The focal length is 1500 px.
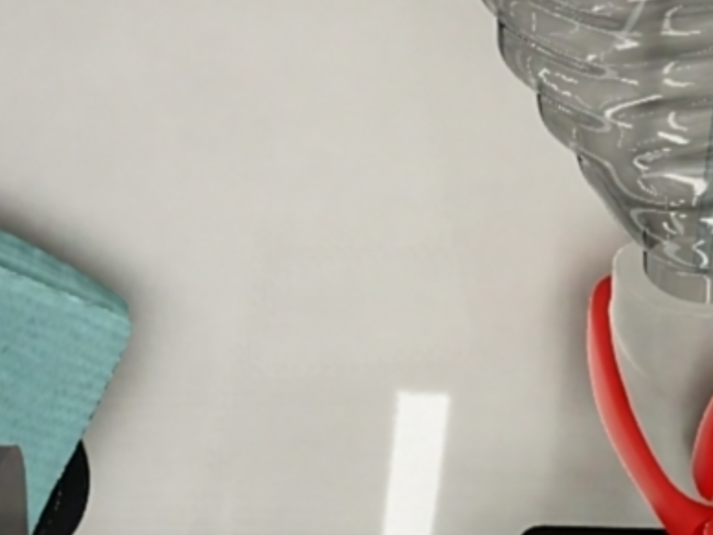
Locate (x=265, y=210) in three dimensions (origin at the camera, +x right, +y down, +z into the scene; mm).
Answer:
(-22, -14, 368)

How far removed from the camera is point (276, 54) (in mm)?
345

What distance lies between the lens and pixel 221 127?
1.163 ft

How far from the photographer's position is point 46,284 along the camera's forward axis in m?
0.363

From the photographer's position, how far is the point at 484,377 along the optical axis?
400 millimetres

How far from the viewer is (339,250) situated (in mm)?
375

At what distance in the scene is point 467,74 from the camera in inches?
13.76

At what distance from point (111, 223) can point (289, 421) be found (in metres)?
0.077

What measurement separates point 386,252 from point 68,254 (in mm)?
79

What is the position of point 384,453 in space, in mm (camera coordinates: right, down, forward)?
(8, 51, 413)

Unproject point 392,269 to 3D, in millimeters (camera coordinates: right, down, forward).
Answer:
(9, 0, 379)

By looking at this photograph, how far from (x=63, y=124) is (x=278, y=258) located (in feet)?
0.207

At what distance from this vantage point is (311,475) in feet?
1.366

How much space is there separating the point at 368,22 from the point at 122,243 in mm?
84

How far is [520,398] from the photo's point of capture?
0.404 m

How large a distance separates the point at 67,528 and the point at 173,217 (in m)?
0.107

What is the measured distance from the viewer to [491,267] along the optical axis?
14.96 inches
